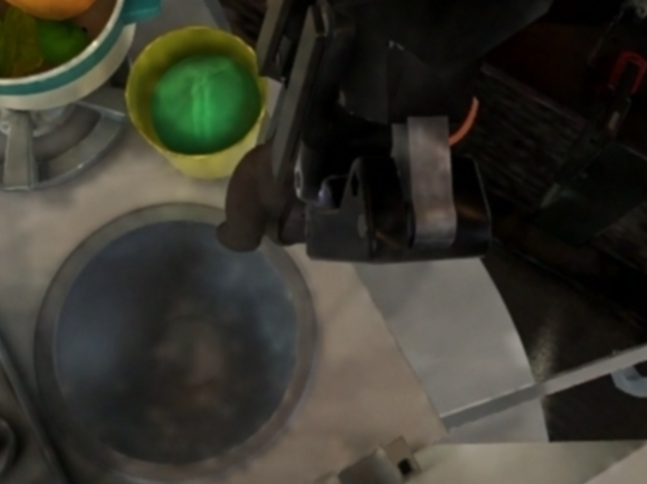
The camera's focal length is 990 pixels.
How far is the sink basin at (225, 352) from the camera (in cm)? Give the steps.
Physical size ≈ 16.6 cm
Edges: (56, 271), (292, 421)
Size in pixels = √((292 − 56)² + (421 − 271)²) = 280 px
Distance from the camera = focal length × physical size ÷ size in pixels = 990 × 16.6 ÷ 280 = 58.7 cm
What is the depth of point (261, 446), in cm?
57.0
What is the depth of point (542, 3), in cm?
19.9
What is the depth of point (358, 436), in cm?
57.7
